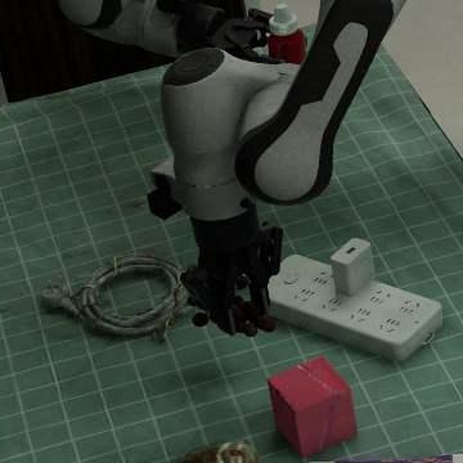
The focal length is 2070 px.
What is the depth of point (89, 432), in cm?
244.0
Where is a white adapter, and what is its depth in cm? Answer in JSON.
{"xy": [354, 269], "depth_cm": 248.7}
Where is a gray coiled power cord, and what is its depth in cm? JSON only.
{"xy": [95, 319], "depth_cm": 259.8}
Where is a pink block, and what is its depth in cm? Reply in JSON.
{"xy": [302, 409], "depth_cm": 228.9}
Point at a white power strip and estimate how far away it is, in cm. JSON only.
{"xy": [311, 299], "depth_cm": 251.7}
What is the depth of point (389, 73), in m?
2.96
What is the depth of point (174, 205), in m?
2.34
